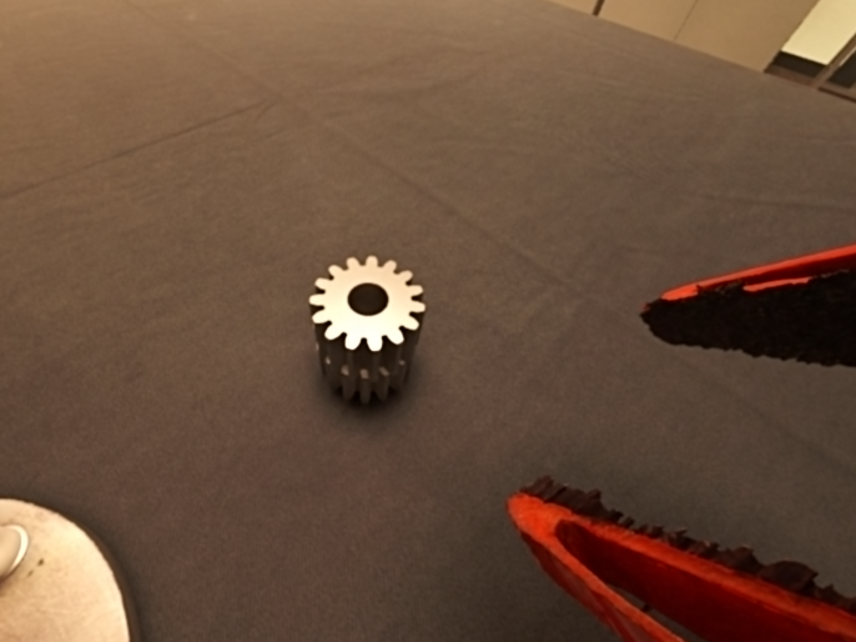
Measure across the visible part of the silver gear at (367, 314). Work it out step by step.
Physical span ≈ 4.4 cm
Endpoints: (361, 266), (377, 379)
Span in the image = √((377 − 361)² + (379 − 266)²) = 114 px
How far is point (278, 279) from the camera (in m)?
0.21
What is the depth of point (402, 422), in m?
0.17
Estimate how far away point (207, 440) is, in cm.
15.6
